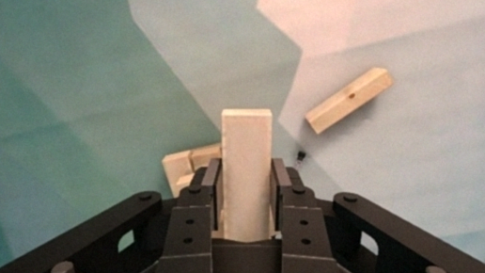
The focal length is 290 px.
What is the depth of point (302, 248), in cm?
7.4
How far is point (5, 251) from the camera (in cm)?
34.2
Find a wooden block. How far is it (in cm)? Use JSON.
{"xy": [242, 148], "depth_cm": 14.5}
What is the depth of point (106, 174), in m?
0.306
